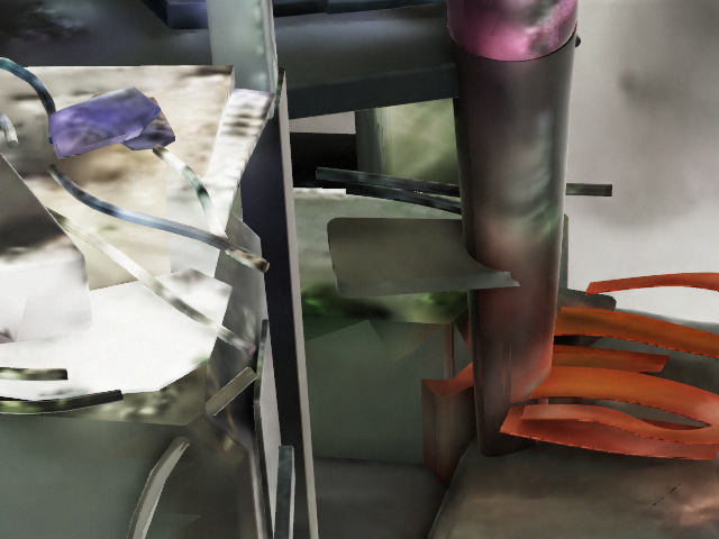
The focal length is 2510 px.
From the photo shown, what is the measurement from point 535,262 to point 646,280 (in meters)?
0.159

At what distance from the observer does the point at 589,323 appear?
1.663 meters

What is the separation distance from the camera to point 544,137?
1.457 metres

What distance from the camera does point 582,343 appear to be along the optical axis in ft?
5.589

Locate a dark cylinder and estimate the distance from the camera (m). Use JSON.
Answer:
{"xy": [516, 238], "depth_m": 1.505}

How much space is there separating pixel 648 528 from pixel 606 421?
7.3cm

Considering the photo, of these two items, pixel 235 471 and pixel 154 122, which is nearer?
pixel 235 471

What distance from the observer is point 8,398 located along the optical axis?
1.103m

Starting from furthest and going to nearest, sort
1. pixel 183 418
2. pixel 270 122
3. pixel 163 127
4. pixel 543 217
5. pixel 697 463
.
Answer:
pixel 697 463 > pixel 543 217 > pixel 270 122 > pixel 163 127 > pixel 183 418

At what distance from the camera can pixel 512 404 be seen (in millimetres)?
1609

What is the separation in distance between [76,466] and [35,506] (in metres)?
0.035

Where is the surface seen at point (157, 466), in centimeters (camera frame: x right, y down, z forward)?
(-8.8, 8.6, 109.3)

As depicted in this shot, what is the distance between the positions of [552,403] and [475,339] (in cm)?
10.9

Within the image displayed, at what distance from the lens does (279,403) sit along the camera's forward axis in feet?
4.945

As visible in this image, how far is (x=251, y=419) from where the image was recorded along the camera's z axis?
1.123 metres

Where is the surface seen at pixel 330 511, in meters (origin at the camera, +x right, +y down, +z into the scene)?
(-0.019, 0.163, 1.689)

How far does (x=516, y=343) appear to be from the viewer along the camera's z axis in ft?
5.146

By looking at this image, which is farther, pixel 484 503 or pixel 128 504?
pixel 484 503
